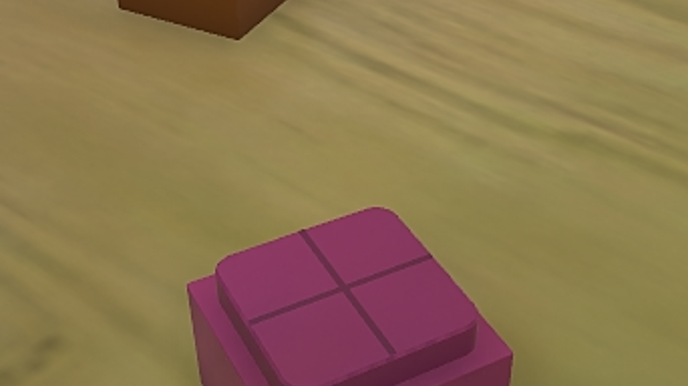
[INFO] dist the pink square brick at [316, 354] to the point at [238, 310]: 1.3 centimetres
[INFO] dist the point at [363, 248] to the point at [413, 378]: 2.0 centimetres
[INFO] dist the point at [391, 292] to the point at [347, 294]: 0.6 centimetres
[INFO] dist the point at [481, 350] to the point at [411, 342]: 1.1 centimetres
